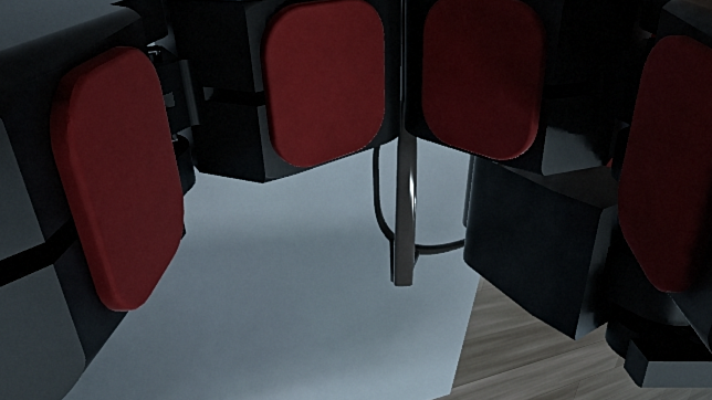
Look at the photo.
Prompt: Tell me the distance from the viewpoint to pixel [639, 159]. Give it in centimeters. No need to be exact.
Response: Somewhere near 8 centimeters.

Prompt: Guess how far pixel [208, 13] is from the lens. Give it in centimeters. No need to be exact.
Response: Pixel [208, 13] sits about 10 centimeters away.

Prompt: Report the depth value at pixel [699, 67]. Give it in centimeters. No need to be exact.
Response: I'd say 7 centimeters.

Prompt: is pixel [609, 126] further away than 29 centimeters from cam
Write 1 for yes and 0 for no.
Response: 0

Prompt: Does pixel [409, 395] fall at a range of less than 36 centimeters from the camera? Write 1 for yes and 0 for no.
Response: 0

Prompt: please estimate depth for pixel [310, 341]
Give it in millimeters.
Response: Roughly 432 millimeters.

